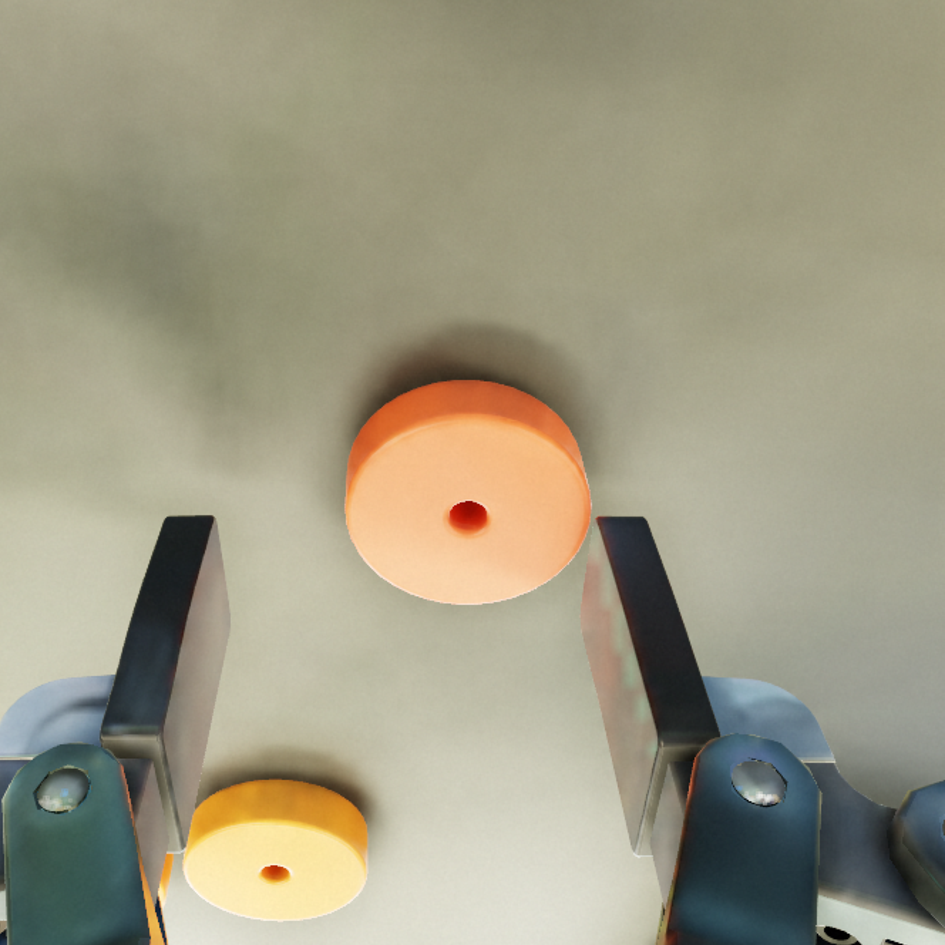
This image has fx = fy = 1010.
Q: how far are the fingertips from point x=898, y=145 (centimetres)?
8.2
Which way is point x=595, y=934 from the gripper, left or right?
right
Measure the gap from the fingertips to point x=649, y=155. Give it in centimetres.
6.2
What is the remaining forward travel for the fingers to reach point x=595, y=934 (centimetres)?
1.4
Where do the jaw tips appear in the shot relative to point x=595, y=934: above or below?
above
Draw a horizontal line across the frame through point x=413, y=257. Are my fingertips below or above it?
below
